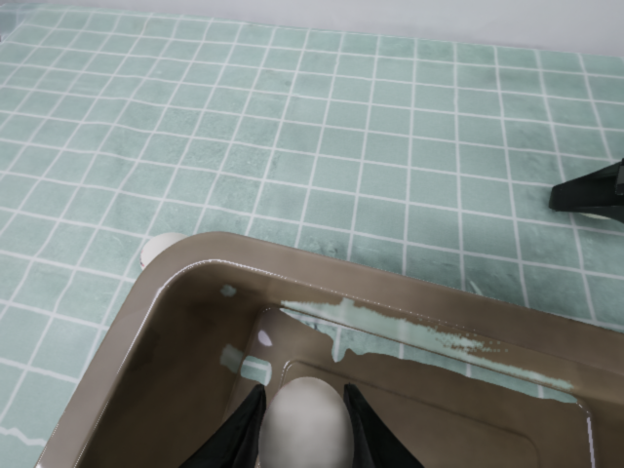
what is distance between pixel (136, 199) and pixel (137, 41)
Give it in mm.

258 mm.

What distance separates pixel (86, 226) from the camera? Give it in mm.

189 mm.

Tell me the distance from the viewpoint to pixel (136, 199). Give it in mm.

200 mm.

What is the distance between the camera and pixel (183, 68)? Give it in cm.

25.8 cm.

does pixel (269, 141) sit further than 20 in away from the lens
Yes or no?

No.

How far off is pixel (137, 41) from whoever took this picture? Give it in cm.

27.8 cm.

